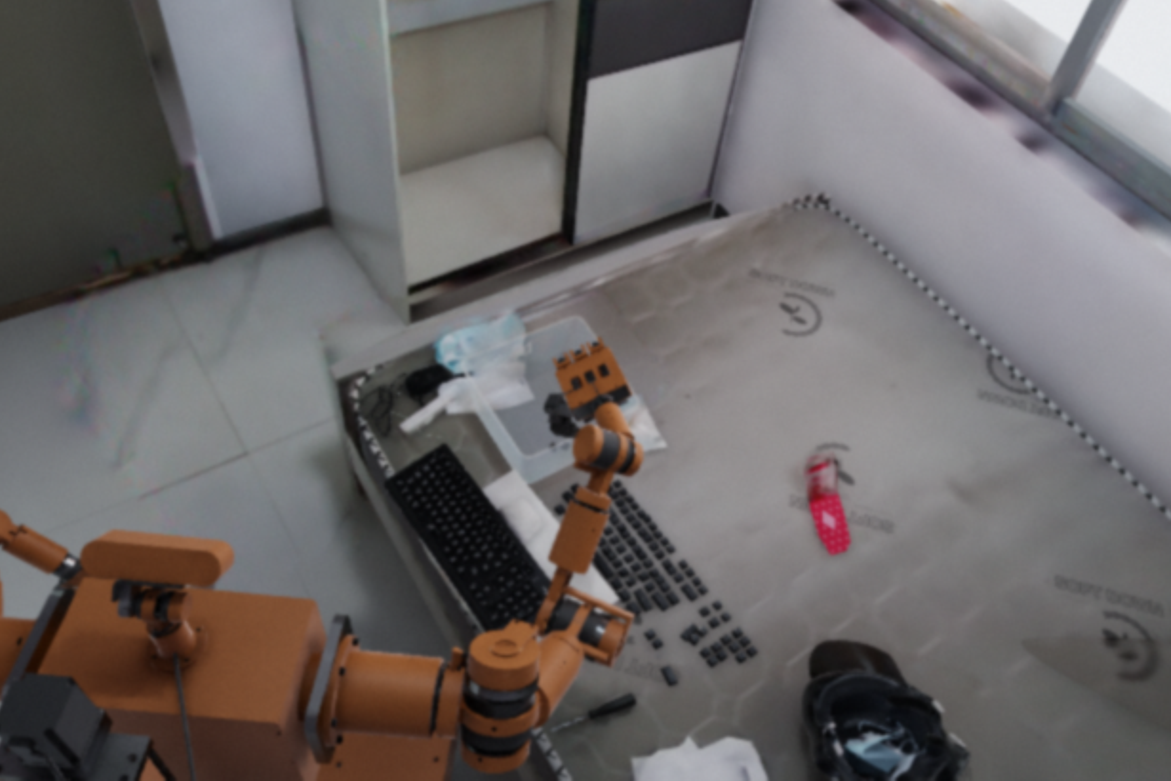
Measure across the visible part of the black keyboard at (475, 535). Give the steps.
True size ≈ 14.4 cm
Endpoints: (437, 562), (502, 516)
Size in pixels = √((502 - 437)² + (562 - 516)²) = 80 px
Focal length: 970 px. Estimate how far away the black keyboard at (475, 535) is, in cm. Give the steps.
Distance from the camera = focal length × true size / size in pixels = 970 × 14.4 / 80 = 174.6 cm
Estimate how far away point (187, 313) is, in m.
2.85
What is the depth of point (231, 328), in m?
2.83
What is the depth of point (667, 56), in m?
2.78
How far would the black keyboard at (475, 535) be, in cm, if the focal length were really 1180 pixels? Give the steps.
Distance from the camera = focal length × true size / size in pixels = 1180 × 14.4 / 80 = 212.4 cm
